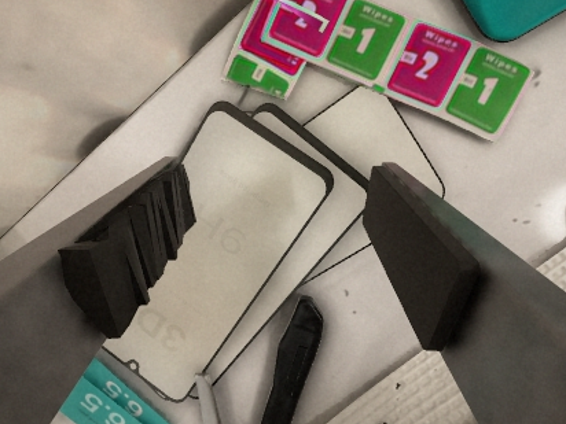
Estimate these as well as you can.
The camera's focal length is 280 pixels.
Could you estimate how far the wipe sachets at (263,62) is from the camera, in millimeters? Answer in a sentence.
The z-distance from the camera to the wipe sachets at (263,62) is 140 millimeters.

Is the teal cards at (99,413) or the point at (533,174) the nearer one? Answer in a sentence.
Depth-wise, of the teal cards at (99,413) and the point at (533,174), the nearer is the point at (533,174).

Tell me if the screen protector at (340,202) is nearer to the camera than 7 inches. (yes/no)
Yes

